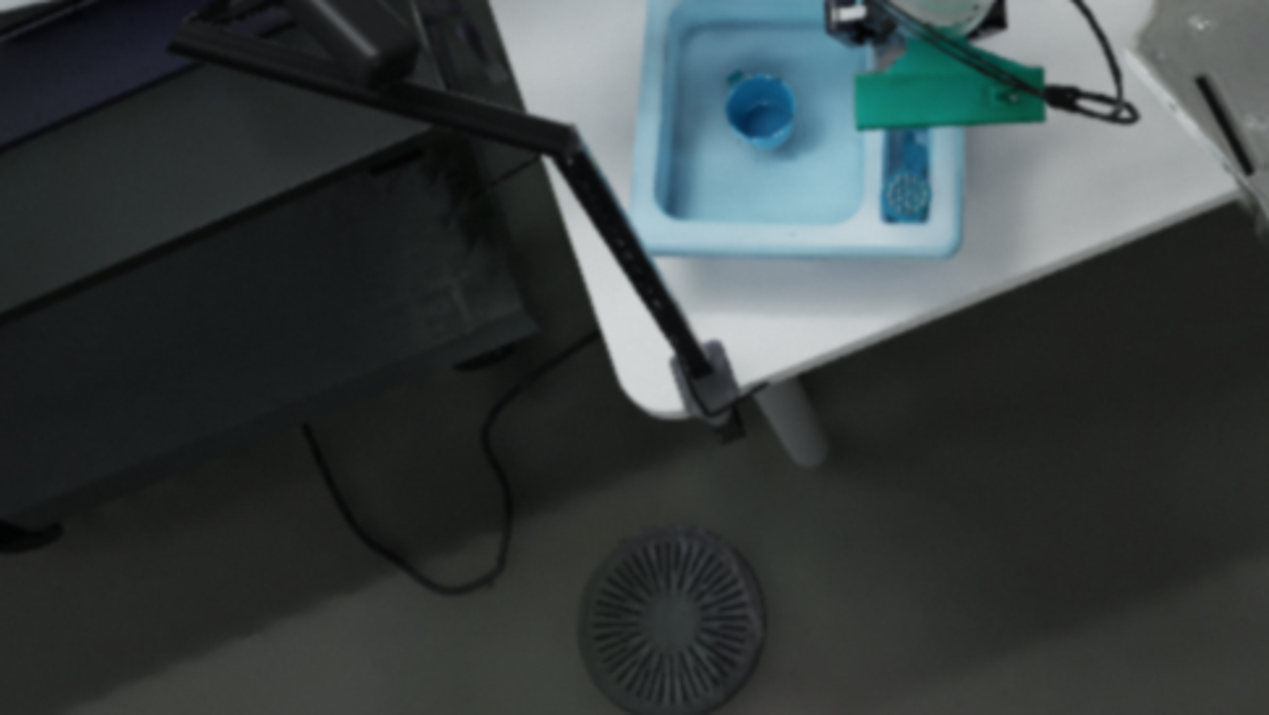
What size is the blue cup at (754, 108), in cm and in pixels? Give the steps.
Real span ≈ 6.1 cm
Edges: (724, 108), (795, 108)
Span in the image = 795 - 724 = 71 px
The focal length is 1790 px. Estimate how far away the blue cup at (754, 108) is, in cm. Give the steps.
Distance = focal length × real span / span in the image = 1790 × 6.1 / 71 = 153.8 cm
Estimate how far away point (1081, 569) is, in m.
2.019
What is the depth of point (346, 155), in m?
1.493
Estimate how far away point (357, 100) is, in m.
1.003
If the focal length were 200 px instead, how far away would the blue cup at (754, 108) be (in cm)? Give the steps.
Distance = focal length × real span / span in the image = 200 × 6.1 / 71 = 17.2 cm
